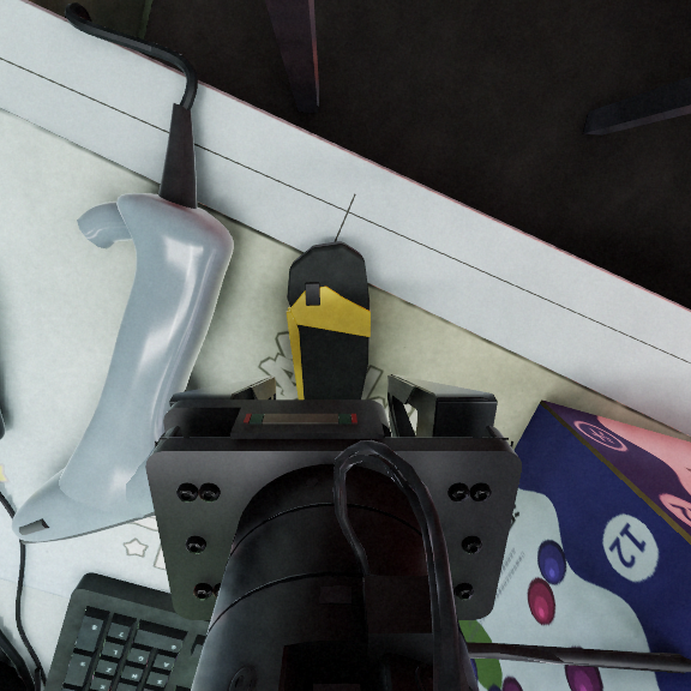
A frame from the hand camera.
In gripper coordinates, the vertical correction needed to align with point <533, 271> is 0.057 m up.
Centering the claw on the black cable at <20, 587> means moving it 0.227 m left and 0.171 m down.
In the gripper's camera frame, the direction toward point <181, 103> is up.
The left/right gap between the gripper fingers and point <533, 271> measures 0.111 m right.
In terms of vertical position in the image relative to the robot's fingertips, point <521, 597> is further down.
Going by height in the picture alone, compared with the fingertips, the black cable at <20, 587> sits lower.
